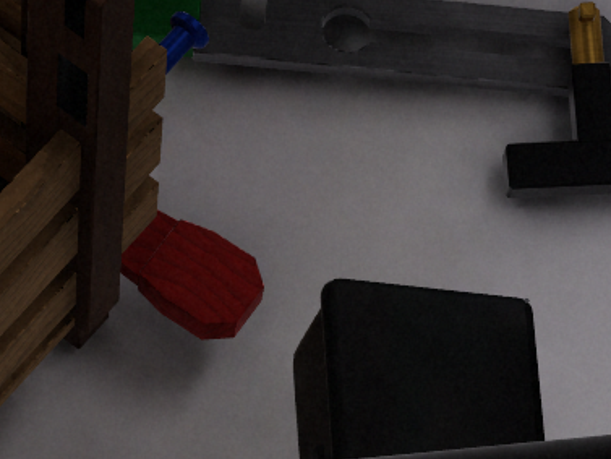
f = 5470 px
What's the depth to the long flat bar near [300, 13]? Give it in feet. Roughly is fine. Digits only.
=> 5
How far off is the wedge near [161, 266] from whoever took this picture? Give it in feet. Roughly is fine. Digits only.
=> 4
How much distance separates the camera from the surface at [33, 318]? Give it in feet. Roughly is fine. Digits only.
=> 4
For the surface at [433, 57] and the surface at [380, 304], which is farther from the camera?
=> surface at [433, 57]
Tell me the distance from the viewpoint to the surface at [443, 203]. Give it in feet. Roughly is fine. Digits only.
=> 4
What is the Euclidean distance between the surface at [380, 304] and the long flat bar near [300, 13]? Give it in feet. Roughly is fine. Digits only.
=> 1
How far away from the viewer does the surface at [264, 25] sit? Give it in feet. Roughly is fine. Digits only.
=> 5
